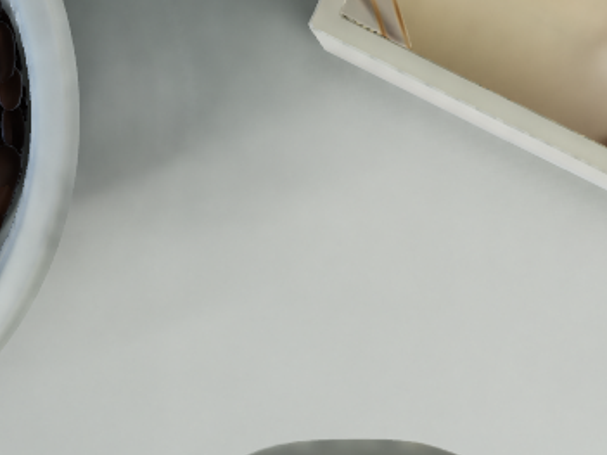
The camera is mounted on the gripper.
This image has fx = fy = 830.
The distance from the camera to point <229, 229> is 22.3 centimeters.
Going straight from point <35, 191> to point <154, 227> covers 5.8 centimeters.
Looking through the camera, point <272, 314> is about 22.6 centimeters away.
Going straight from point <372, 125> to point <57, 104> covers 8.3 centimeters.
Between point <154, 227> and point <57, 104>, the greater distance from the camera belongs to point <154, 227>.
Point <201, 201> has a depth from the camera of 22.3 centimeters.
